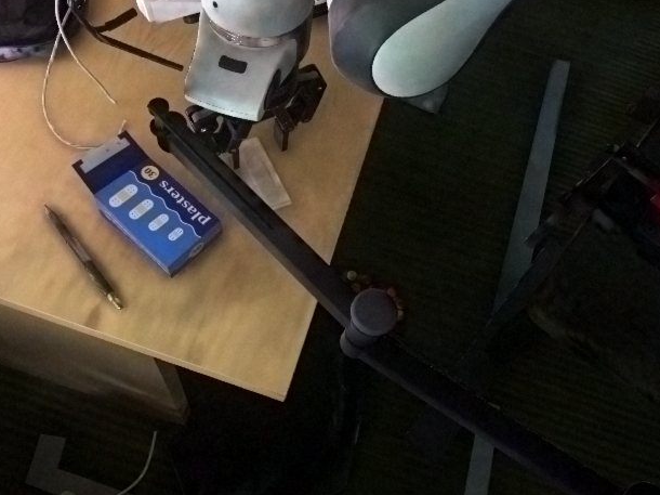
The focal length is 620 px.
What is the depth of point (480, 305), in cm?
149.0
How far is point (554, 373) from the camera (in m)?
1.444
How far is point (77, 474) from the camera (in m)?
1.250
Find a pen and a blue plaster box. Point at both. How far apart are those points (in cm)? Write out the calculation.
Pen: pixel (91, 266), depth: about 61.6 cm
Blue plaster box: pixel (169, 209), depth: about 61.4 cm
Offset across the image: about 9.6 cm
Depth offset = 61.6 - 61.4 = 0.2 cm
Straight-line distance = sqrt(offset across the image^2 + depth offset^2) = sqrt(9.6^2 + 0.2^2) = 9.6 cm
